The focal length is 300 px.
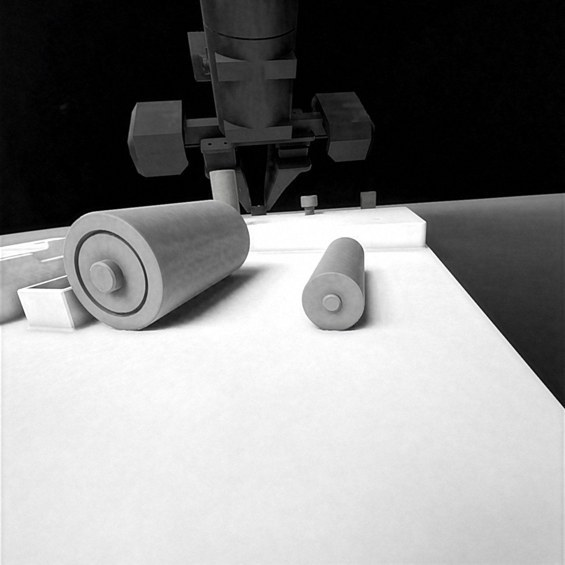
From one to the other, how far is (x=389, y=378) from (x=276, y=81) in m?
0.201

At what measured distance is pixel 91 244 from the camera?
3.06 inches

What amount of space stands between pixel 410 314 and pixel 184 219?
0.071 metres

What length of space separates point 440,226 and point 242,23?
0.700ft

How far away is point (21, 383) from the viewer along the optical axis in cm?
6.2

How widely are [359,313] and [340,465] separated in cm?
3.8

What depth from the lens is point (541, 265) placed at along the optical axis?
135mm

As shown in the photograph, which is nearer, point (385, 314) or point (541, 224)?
point (385, 314)

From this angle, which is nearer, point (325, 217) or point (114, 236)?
point (114, 236)

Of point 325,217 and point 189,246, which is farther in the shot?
point 325,217

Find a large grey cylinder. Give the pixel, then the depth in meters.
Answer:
(146, 257), 0.074 meters

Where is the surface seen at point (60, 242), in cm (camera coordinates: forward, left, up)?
(15.0, 11.2, 2.0)

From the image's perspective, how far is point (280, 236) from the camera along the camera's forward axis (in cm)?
16.8

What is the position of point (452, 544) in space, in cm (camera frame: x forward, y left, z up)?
(2.9, -1.6, -2.5)

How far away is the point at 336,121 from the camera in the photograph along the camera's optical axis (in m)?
0.226

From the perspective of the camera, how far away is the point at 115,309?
83 millimetres

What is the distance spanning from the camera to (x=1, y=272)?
96 millimetres

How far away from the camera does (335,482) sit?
3.6 centimetres
